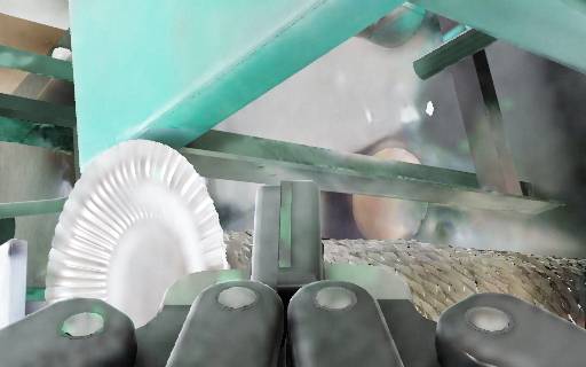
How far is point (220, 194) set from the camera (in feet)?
5.721

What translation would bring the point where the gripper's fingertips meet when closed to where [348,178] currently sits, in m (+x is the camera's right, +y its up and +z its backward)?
(0.060, 0.014, -0.618)

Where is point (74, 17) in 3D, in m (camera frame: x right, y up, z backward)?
(-0.196, 0.149, -0.632)

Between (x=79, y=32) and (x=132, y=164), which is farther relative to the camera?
(x=79, y=32)

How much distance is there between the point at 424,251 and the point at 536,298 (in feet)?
0.448

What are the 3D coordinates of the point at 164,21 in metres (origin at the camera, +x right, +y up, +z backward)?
(-0.094, 0.119, -0.515)

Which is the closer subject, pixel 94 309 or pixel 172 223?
pixel 94 309

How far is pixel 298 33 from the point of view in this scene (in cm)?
42.9

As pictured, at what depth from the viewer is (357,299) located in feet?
0.295

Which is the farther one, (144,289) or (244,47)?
(144,289)

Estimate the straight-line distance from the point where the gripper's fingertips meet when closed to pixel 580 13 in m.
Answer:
0.409

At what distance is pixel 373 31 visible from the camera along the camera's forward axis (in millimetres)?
1279

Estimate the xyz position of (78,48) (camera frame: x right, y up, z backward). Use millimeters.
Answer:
(-189, 119, -621)

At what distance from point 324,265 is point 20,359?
0.046m

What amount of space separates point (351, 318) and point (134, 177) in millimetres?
462

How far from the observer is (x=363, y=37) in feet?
4.269

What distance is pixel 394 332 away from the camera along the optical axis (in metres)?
0.091

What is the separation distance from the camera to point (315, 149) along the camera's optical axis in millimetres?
790

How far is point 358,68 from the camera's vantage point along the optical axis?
142.5 centimetres

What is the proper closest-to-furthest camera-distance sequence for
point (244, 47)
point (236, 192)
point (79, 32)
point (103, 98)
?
1. point (244, 47)
2. point (103, 98)
3. point (79, 32)
4. point (236, 192)

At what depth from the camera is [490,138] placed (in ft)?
3.238

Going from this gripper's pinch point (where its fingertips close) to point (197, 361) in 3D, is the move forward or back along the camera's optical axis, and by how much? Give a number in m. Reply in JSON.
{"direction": "back", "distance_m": 0.058}

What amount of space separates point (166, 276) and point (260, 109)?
3.819 ft

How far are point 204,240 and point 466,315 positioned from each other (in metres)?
0.390

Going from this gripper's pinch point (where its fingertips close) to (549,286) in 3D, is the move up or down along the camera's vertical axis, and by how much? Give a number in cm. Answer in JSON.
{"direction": "down", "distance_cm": 10.2}

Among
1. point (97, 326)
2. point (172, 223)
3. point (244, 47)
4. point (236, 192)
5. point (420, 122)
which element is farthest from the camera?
point (236, 192)

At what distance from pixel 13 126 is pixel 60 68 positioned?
35.3 centimetres
